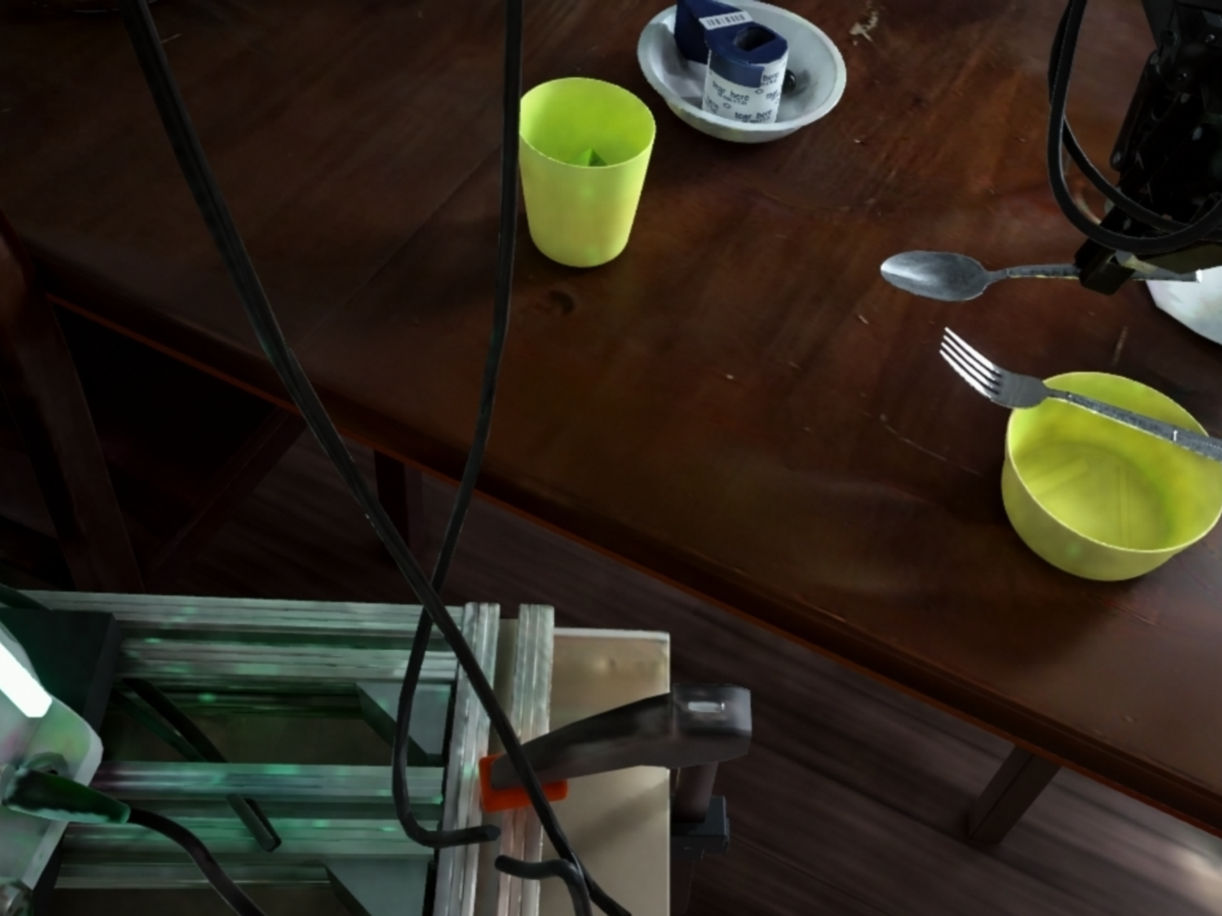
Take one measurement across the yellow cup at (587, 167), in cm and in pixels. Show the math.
Actual size ~ 10.4 cm
Endpoints: (587, 79), (587, 267)
Size in the image = 267 - 79 = 188 px
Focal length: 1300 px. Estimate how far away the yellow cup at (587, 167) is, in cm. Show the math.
Depth = focal length * actual size / size in the image = 1300 * 10.4 / 188 = 71.9 cm
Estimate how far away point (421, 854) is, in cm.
49.3
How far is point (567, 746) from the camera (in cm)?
50.1
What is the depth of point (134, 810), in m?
0.449
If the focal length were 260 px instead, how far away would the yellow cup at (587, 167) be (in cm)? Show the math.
Depth = focal length * actual size / size in the image = 260 * 10.4 / 188 = 14.4 cm
